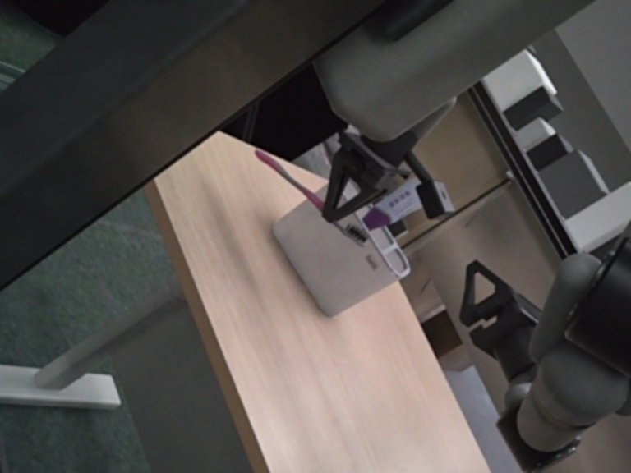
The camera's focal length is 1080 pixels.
Prompt: I'd like to know which is nearer the camera: pixel (195, 459) or pixel (376, 430).
Response: pixel (376, 430)

Prompt: What distance is pixel (300, 250) from the camera at? Report lengths in metres. A rough figure will do.
Response: 1.4 meters

Prompt: If you stretched a string from pixel (376, 430) straight to pixel (250, 19), how long would it be? Report lengths in metres. A rough figure will do.
Response: 0.6 meters

Prompt: Which has the lower depth value, pixel (319, 420) or pixel (94, 472)?
Response: pixel (319, 420)

